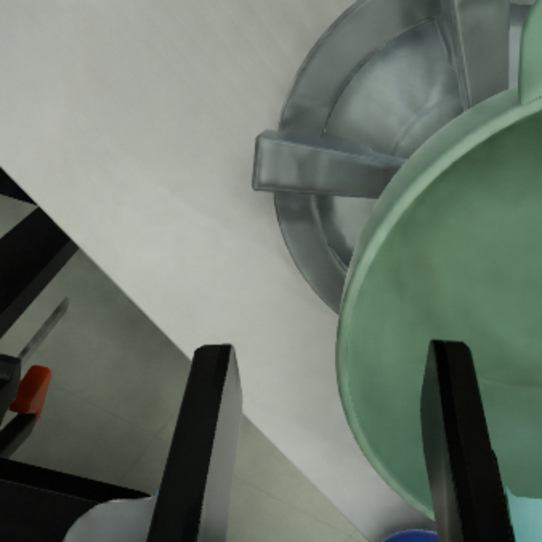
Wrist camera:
Euclidean distance to the surface at 246,201 from fingertips = 9.4 cm
side offset from the jaws to the surface at 417,456 = 2.3 cm to the right
the surface at 417,456 ahead of fingertips along the gripper's axis = 0.9 cm
end effector tip to the surface at 481,249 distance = 7.0 cm
